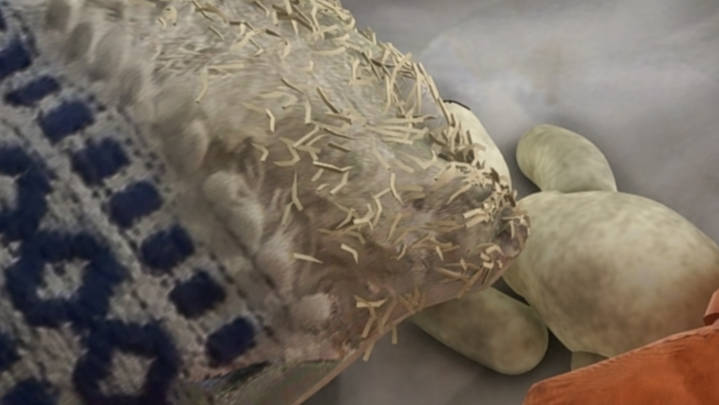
i need the depth for the spot at pixel (641, 249)
Answer: about 40.9 inches
From the camera, how far is the spot at pixel (442, 355)?
Answer: about 42.7 inches
Taking depth into account, what's the distance between the spot at pixel (184, 78) and the spot at pixel (232, 234)?
Answer: about 2.4 inches
So how far away from us is the spot at pixel (184, 78) in this picture?
Answer: about 39.6 inches
